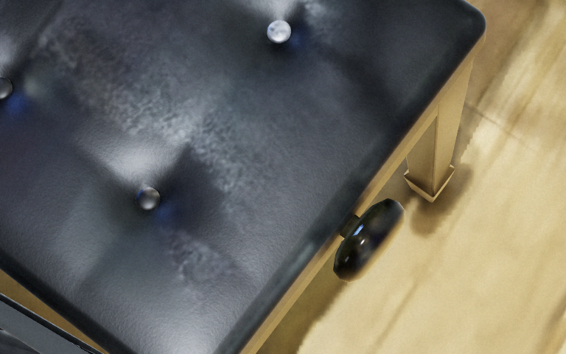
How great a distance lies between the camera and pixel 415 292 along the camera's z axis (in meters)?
1.53

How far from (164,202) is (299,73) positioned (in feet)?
0.43

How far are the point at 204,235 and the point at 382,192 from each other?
0.51 m

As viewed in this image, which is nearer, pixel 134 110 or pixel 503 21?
pixel 134 110

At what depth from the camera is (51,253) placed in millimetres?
1071

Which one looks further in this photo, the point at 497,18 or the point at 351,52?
the point at 497,18

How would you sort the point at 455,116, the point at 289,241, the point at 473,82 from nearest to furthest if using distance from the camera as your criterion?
the point at 289,241 → the point at 455,116 → the point at 473,82

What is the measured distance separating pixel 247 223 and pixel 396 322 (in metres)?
0.49

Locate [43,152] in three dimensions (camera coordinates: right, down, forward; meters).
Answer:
(-0.168, -0.017, 1.087)

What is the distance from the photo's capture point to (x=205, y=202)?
1070mm

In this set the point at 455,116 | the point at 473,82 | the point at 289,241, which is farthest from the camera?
the point at 473,82

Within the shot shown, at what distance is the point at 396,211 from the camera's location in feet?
3.58

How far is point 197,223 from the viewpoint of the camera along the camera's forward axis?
1.07m

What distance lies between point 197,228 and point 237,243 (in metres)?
0.03

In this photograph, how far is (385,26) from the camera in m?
1.09

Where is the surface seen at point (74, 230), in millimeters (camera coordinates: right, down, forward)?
(-144, 37, 1073)

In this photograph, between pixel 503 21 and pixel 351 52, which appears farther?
pixel 503 21

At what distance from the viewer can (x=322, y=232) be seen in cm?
106.7

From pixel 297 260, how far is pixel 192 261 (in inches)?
2.82

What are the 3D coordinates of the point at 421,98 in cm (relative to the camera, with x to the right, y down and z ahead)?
(9.6, -5.5, 108.1)

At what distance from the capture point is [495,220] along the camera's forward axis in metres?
1.54

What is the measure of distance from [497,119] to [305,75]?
51.5 centimetres

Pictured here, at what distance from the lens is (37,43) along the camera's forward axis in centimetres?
110.9
